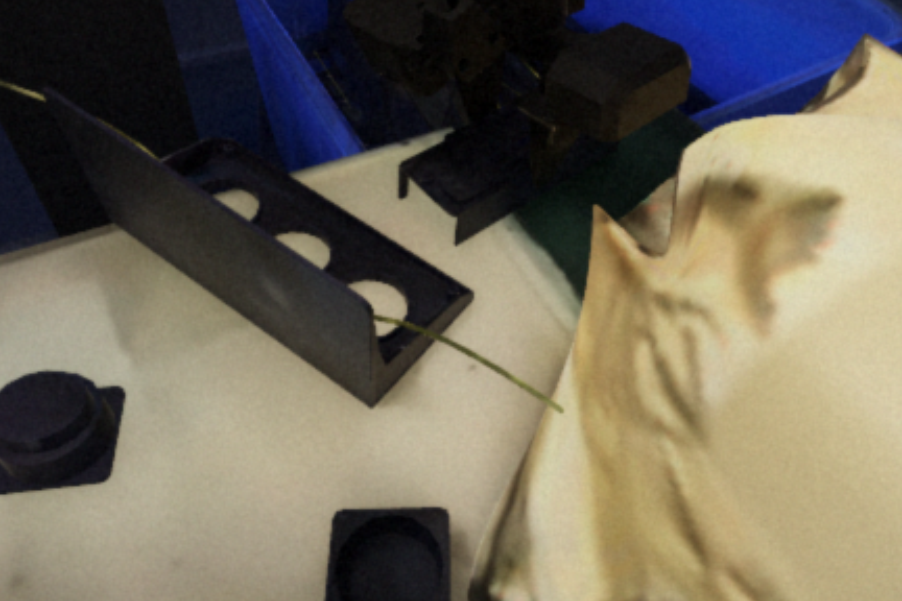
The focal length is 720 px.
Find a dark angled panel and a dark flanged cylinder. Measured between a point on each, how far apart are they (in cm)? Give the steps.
Dark angled panel: pixel (243, 247), depth ~ 29.1 cm
Dark flanged cylinder: pixel (61, 424), depth ~ 27.5 cm
Gap across the image ~ 9.2 cm
Depth gap = 29.1 - 27.5 = 1.6 cm
Distance = sqrt(gap across the image**2 + depth gap**2) = sqrt(9.2**2 + 1.6**2) = 9.3 cm
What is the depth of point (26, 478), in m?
0.281
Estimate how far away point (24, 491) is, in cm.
28.4
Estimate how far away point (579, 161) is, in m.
0.440
